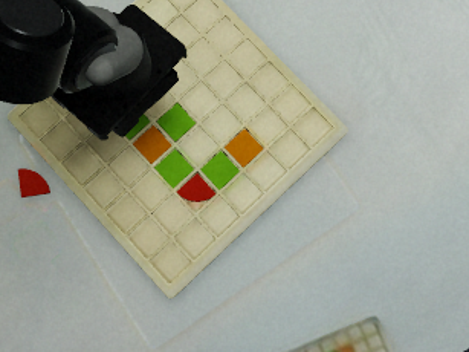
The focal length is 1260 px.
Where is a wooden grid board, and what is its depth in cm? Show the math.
Pixel: (240, 72)
Opposite edges: (88, 207), (267, 46)
Apparent size = √((267 − 88)² + (207 − 46)²) = 241 px
Actual size ≈ 21.8 cm
Distance = focal length × actual size ÷ apparent size = 1260 × 21.8 ÷ 241 = 114.0 cm
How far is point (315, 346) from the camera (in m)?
1.107
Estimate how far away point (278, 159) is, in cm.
114.0
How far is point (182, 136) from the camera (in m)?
1.139
